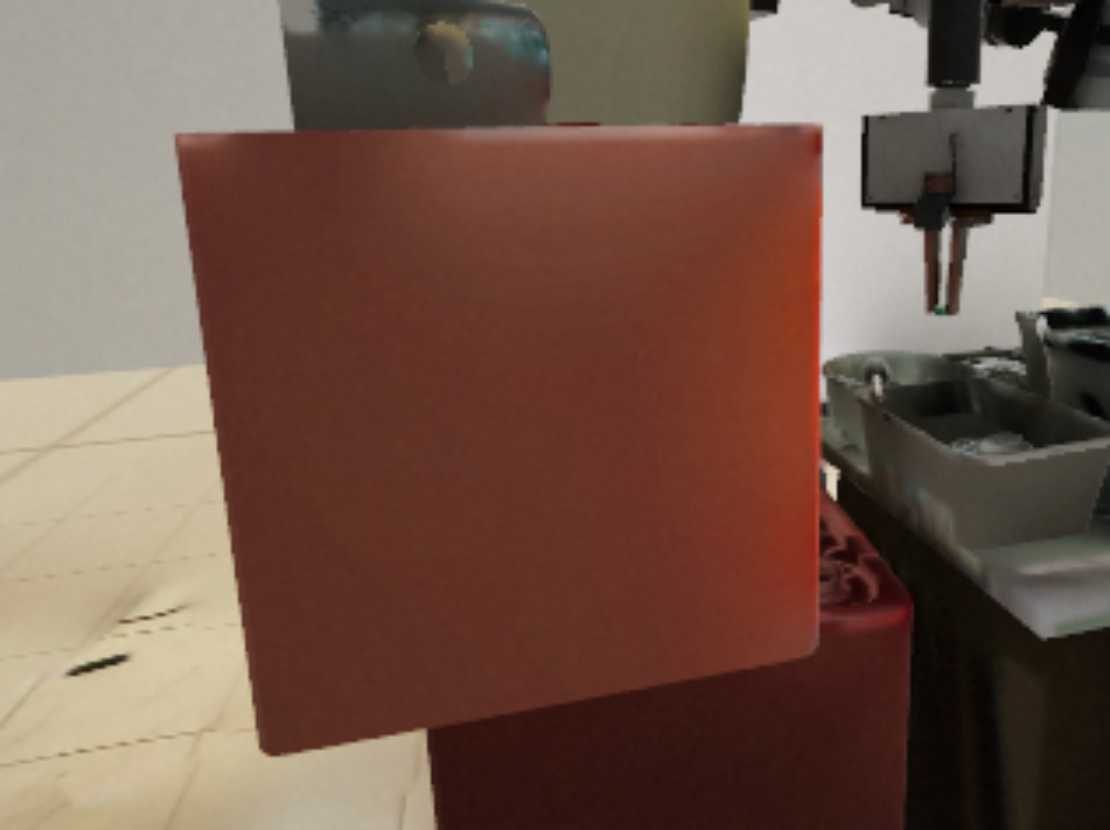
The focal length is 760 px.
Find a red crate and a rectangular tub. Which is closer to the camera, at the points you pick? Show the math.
Red crate: pixel (579, 516), depth ≈ 34.1 cm
Rectangular tub: pixel (1048, 509), depth ≈ 48.5 cm
Comparison: 34.1 < 48.5
Answer: red crate
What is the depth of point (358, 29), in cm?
29.3
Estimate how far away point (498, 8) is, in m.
0.324
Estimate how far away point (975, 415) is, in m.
0.621
